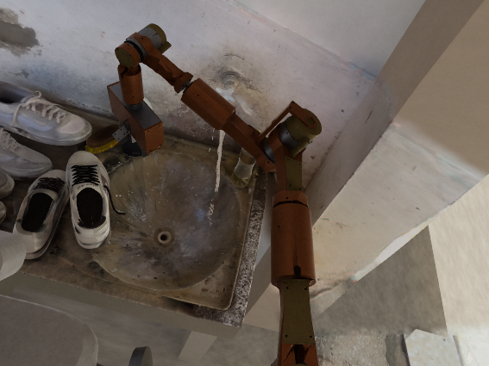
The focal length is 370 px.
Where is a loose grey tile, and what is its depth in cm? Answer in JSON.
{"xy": [429, 361], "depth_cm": 188.2}
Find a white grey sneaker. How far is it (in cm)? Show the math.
Location: (25, 114)
Edges: (27, 137), (41, 96)
Apparent size = √((41 - 27)² + (137 - 96)²) = 43 px
Actual size ≈ 13.2 cm
Depth = focal length × actual size / apparent size = 370 × 13.2 / 43 = 113.6 cm
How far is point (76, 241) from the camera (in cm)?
96.2
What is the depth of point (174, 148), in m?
1.23
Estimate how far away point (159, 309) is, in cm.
90.0
